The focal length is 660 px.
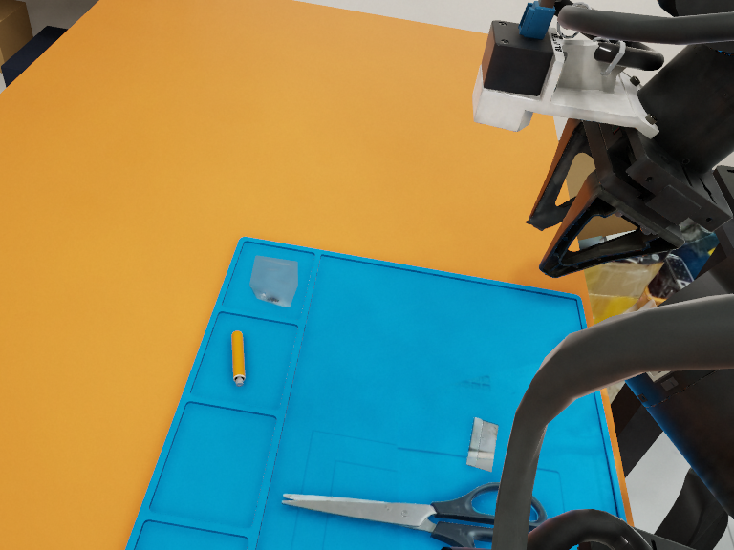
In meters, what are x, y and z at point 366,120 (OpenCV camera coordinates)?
(-0.001, -0.174, 0.741)

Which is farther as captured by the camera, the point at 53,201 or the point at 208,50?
the point at 208,50

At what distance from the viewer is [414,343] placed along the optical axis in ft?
1.671

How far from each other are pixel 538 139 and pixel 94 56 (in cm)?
52.4

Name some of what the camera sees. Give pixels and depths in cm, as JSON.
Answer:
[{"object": "silver metal plate", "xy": [484, 433], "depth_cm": 45.6}, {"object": "black handled scissors", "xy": [378, 509], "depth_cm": 40.2}, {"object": "translucent small bag", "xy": [278, 279], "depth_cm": 53.5}, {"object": "orange cylinder", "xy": [236, 363], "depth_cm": 46.4}]

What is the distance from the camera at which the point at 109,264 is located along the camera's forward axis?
0.532 metres

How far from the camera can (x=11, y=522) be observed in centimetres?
37.6

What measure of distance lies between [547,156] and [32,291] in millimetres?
534

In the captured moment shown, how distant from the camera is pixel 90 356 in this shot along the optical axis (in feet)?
1.525

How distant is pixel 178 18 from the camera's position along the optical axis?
2.837 feet

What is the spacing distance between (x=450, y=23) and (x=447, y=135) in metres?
1.197

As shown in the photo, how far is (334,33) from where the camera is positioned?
0.892 m

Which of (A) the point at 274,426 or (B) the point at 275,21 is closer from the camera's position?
(A) the point at 274,426

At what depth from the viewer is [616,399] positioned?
0.892 metres

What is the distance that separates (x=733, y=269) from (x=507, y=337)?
37.9 cm

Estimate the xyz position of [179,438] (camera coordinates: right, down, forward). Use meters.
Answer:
(-0.121, 0.106, 0.425)

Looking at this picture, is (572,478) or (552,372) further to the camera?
(572,478)

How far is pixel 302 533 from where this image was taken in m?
0.391
